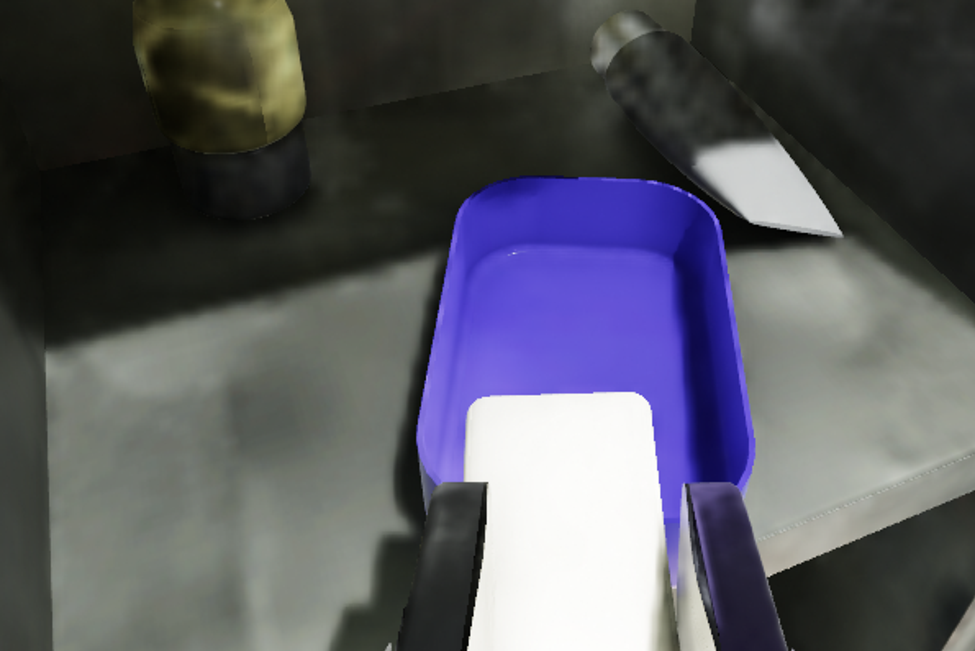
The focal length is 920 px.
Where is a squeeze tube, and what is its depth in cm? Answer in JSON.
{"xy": [731, 135], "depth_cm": 27.7}
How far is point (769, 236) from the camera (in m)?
0.276
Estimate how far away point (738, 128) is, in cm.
28.1
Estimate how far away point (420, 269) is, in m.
0.261
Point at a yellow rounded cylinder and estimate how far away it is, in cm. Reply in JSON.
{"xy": [202, 58], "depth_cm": 23.5}
